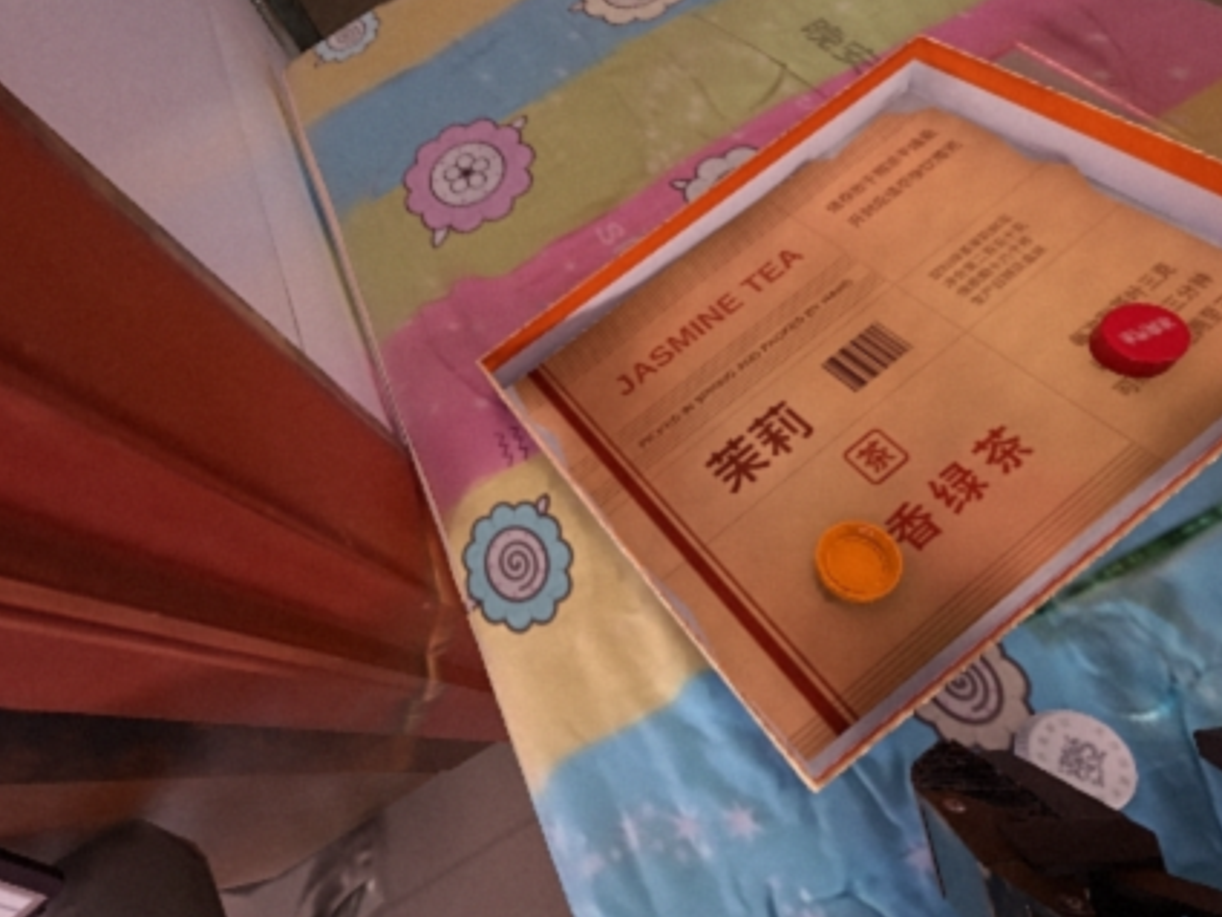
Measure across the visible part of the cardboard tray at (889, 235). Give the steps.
Real size ≈ 31.0 cm
Edge pixels: (643, 579), (1188, 147)
Apparent size = √((1188 - 643)² + (579 - 147)²) = 695 px
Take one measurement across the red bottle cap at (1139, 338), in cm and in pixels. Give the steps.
Real size ≈ 3.2 cm
Edge pixels: (1139, 303), (1139, 377)
Apparent size = 377 - 303 = 74 px
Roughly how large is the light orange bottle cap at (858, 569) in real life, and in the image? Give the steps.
Real size ≈ 3.3 cm
Edge pixels: (858, 522), (858, 602)
Apparent size = 602 - 522 = 80 px
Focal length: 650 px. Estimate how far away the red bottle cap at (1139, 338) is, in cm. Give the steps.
Distance = focal length · real size / apparent size = 650 · 3.2 / 74 = 28.1 cm
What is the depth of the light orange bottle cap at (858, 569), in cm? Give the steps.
Distance = focal length · real size / apparent size = 650 · 3.3 / 80 = 26.8 cm
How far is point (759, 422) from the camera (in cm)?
30.6
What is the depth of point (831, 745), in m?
0.242
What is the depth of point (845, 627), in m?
0.257
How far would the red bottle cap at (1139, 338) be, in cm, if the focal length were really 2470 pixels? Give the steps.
Distance = focal length · real size / apparent size = 2470 · 3.2 / 74 = 106.8 cm
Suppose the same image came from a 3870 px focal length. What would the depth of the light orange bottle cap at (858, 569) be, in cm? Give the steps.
Distance = focal length · real size / apparent size = 3870 · 3.3 / 80 = 159.6 cm
